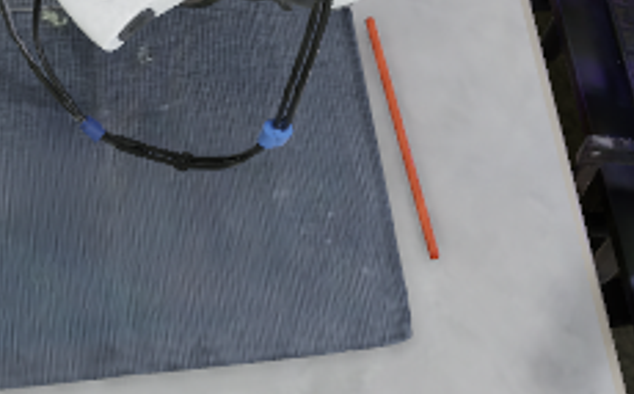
(1) What's the camera's distance to the surface at (301, 117)? Roughly is fine.
Solution: Roughly 116 cm.
(2) From this vantage point, how far off is the surface at (175, 197)? Roughly is fine.
Solution: Roughly 112 cm.
(3) Let me know the depth of the surface at (618, 158). Roughly is fine.
Solution: Roughly 117 cm.
(4) Not the pixel distance, the real one: how far is the surface at (175, 197) from the surface at (497, 318)? Roughly is fine.
Solution: Roughly 27 cm.
(5) What's the camera depth reading for the surface at (119, 337)? Roughly is fine.
Solution: Roughly 106 cm.
